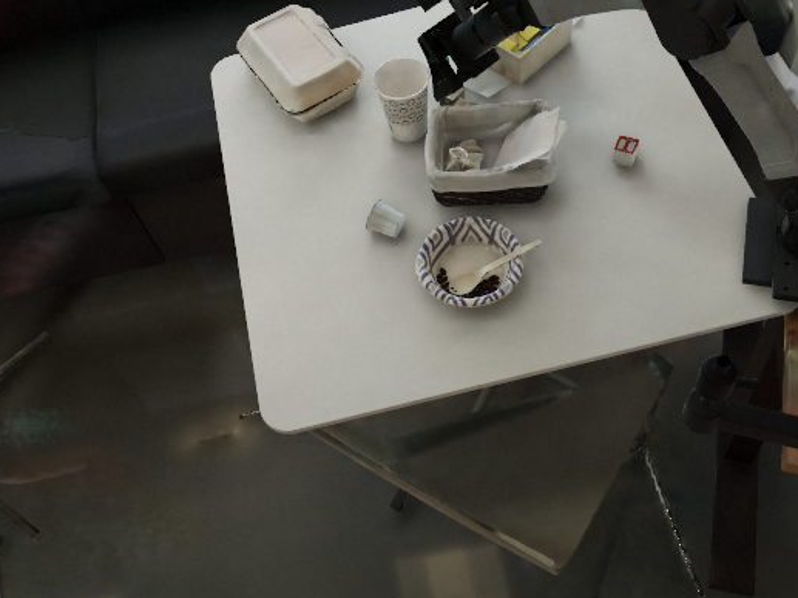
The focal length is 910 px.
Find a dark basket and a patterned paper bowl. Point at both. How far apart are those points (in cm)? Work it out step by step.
Dark basket: at (483, 200), depth ≈ 137.0 cm
Patterned paper bowl: at (449, 244), depth ≈ 134.2 cm
Offset across the image ≈ 8.8 cm
Depth offset = 137.0 − 134.2 = 2.8 cm
Total distance = √(offset across the image² + depth offset²) = √(8.8² + 2.8²) = 9.2 cm
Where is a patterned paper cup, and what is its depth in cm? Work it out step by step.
Position in the image: (402, 104)
Opposite edges: (402, 57), (402, 140)
Apparent size = 140 − 57 = 83 px
Actual size ≈ 13.1 cm
Distance = focal length × actual size ÷ apparent size = 910 × 13.1 ÷ 83 = 143.6 cm
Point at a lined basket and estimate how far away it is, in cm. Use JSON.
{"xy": [496, 130], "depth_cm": 141.6}
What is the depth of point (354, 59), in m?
1.535
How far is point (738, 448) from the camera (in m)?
1.667
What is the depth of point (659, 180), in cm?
135.6
